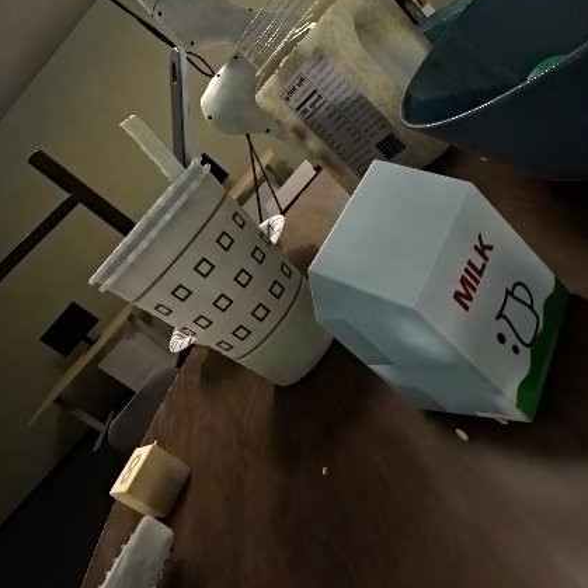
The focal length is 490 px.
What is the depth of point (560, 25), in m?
0.257
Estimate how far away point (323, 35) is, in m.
0.303
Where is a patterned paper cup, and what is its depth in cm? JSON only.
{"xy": [235, 267], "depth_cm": 24.5}
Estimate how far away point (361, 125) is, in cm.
33.6
